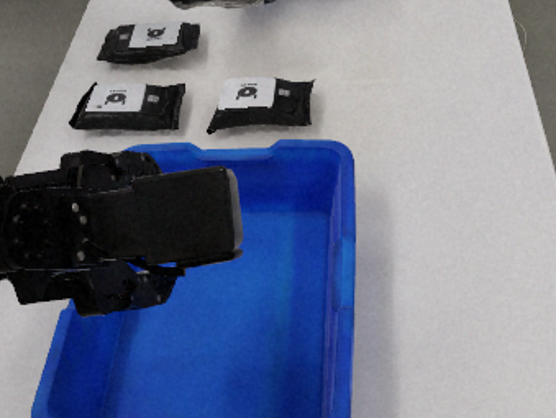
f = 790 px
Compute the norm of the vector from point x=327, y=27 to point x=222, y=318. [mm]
483

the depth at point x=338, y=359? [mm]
595

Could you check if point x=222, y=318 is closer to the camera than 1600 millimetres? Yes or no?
Yes

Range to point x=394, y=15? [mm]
1049

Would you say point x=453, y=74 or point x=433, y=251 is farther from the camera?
point x=453, y=74

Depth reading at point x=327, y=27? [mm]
1045

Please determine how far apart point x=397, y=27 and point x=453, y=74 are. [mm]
125

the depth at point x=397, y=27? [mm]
1029

